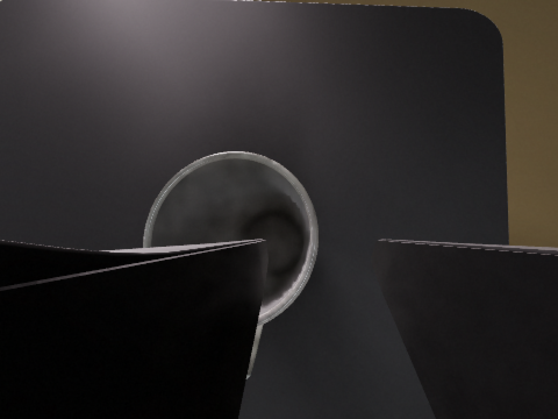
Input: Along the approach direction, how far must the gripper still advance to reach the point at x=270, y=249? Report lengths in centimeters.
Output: 9.2 cm
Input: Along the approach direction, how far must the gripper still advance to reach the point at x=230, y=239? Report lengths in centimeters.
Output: 8.1 cm
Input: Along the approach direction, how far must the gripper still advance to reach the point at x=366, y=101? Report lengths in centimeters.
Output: 20.9 cm
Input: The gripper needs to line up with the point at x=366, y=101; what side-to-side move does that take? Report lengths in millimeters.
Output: 70 mm right
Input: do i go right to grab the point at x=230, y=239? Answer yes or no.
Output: No
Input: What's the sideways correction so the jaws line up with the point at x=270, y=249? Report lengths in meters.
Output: 0.036 m left
